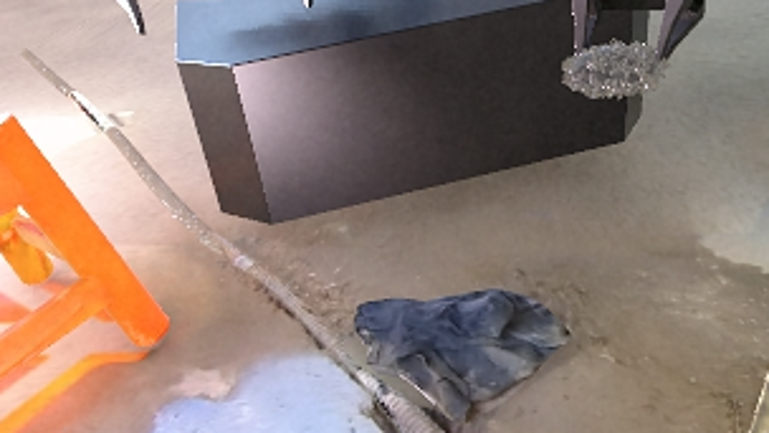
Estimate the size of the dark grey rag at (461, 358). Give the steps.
Actual size ≈ 18.2 cm
Edge pixels: (372, 367), (558, 349)
Size in pixels = √((558 − 372)² + (367 − 349)²) = 187 px
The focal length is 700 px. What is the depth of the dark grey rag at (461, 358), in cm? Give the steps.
Distance from the camera = focal length × actual size / size in pixels = 700 × 18.2 / 187 = 68.1 cm
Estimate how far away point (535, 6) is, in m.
0.82
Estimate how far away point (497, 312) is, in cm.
70.9
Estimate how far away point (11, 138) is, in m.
0.64
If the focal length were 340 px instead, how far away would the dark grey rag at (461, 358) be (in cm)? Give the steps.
Distance from the camera = focal length × actual size / size in pixels = 340 × 18.2 / 187 = 33.1 cm
